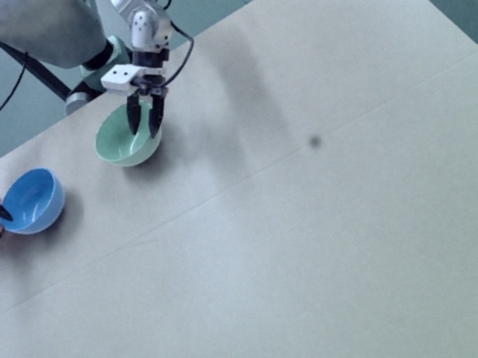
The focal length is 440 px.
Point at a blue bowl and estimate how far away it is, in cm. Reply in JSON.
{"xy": [37, 212], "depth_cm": 87.7}
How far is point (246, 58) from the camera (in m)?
0.85
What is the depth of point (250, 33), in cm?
87.7
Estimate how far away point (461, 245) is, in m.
0.53
